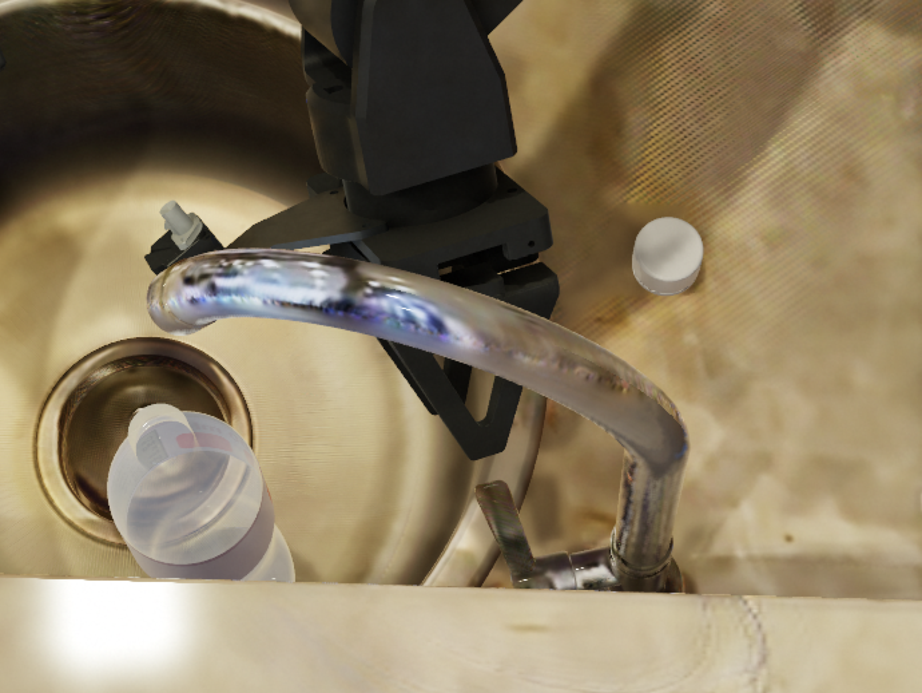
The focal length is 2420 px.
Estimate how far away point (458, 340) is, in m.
0.745
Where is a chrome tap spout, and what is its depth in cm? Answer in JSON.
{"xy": [548, 364], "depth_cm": 75.0}
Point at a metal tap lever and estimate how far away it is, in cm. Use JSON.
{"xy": [517, 553], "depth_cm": 98.6}
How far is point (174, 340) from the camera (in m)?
1.256
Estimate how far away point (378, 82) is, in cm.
84.3
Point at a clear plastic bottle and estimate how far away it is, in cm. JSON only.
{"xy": [207, 522], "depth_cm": 104.2}
